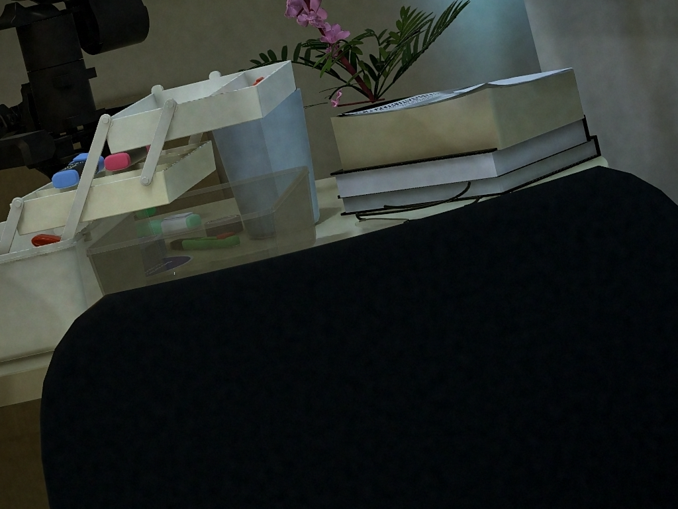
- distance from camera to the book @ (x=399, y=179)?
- 7.4 ft.
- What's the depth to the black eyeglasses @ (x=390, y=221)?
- 7.1 ft.
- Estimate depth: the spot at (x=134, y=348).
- 3.5 ft.
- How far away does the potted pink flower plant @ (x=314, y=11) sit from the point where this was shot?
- 8.2 ft.
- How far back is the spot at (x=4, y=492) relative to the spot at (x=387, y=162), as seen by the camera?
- 2.5 ft.
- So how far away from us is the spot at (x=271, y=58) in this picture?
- 8.1 ft.
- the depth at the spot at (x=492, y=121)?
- 7.1 ft.
